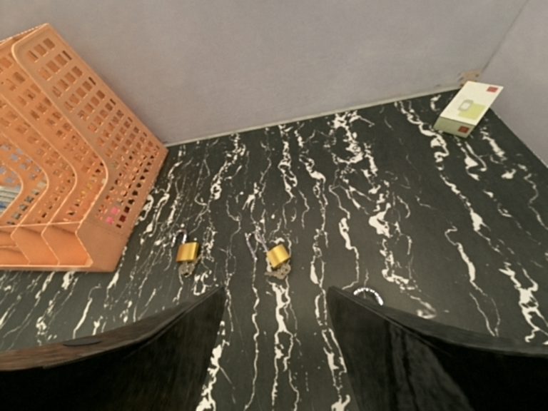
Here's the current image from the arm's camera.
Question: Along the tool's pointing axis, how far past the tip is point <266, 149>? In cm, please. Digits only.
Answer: 37.9

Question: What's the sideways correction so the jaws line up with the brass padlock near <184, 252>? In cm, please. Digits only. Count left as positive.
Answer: +15.8

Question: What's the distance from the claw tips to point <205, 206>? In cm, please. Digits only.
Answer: 33.0

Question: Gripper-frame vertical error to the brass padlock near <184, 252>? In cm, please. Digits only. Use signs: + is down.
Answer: +15.0

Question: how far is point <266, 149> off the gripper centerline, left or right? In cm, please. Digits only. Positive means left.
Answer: +1.8

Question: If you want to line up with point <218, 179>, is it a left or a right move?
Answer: left

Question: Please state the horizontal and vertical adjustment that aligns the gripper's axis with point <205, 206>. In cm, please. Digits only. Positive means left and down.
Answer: (+14.2, +10.8)

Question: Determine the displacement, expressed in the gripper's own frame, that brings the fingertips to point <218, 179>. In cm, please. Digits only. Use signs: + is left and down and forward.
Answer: (+12.5, +6.9, +33.4)

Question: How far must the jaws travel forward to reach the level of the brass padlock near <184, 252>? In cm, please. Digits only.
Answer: 18.5

